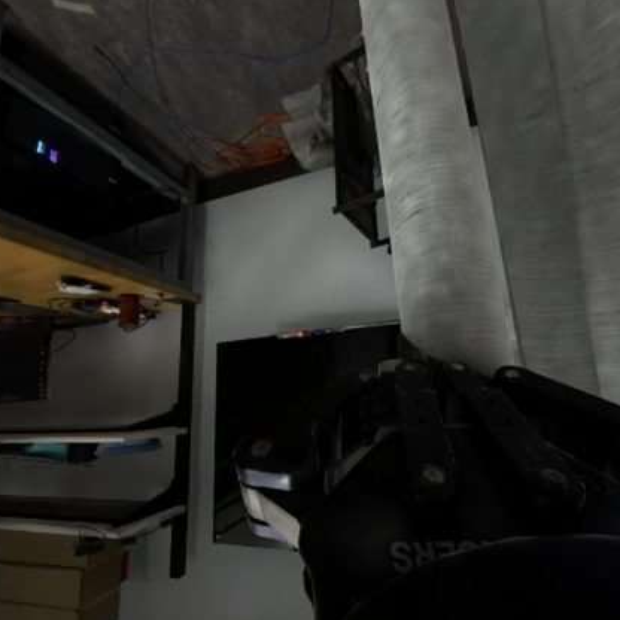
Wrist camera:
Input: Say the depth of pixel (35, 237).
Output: ~1.169 m
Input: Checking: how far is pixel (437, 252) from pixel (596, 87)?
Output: ~0.197 m
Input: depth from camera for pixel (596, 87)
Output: ~0.206 m
